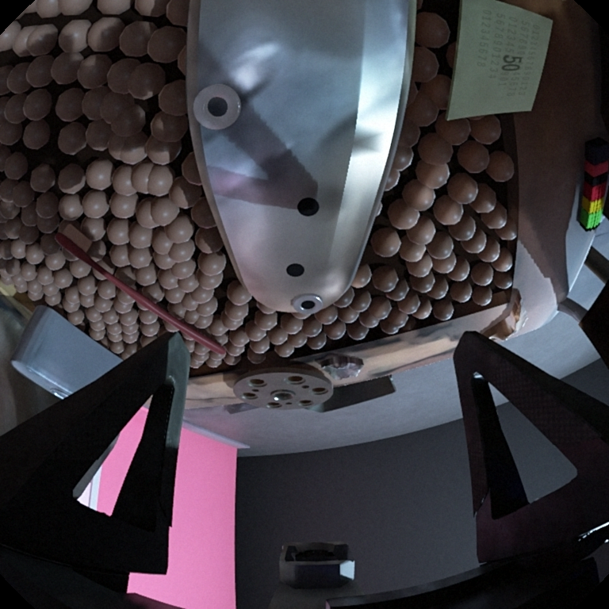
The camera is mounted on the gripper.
* **depth order the grey metal disc near (x=281, y=385) vs the metal cover near (x=293, y=186) - farther:** the grey metal disc
* **camera depth of the red toothbrush near (x=74, y=243):** 14 cm
* **the spot at pixel (x=496, y=466) distance from viewpoint:** 6 cm
* **point-to-point distance the pale green paper near (x=479, y=79)–the multicoloured striped block near (x=589, y=202):** 13 cm
* **measured depth of the multicoloured striped block near (x=589, y=202):** 12 cm
* **depth to the pale green paper near (x=479, y=79):** 8 cm
